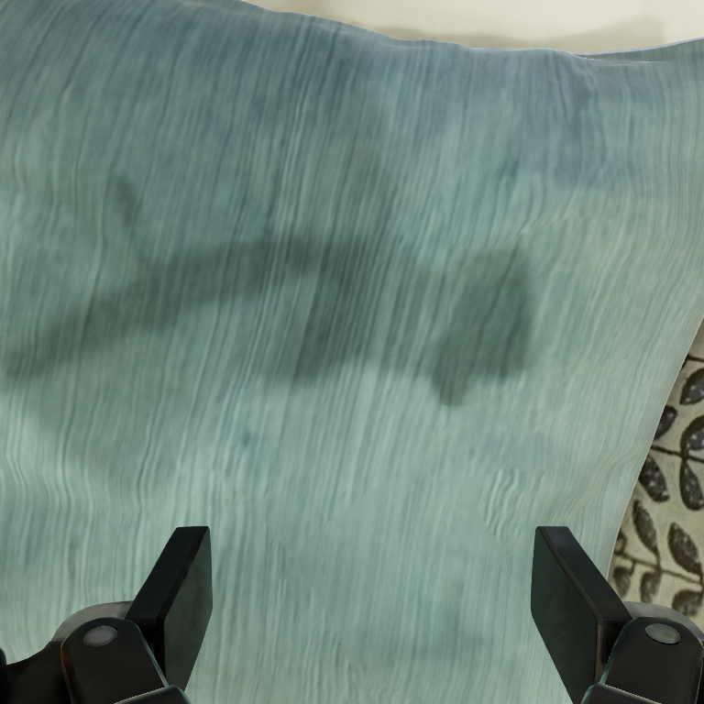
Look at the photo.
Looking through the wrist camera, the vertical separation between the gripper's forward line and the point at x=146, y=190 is 85mm up.
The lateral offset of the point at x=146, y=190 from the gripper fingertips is 76mm left.
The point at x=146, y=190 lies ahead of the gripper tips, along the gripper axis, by 95mm.
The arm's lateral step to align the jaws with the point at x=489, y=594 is 45mm right.
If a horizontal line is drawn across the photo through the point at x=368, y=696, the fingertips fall above it.
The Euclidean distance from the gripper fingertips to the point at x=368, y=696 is 112mm.
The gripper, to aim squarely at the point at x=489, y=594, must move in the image down.
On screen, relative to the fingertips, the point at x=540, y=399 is higher.
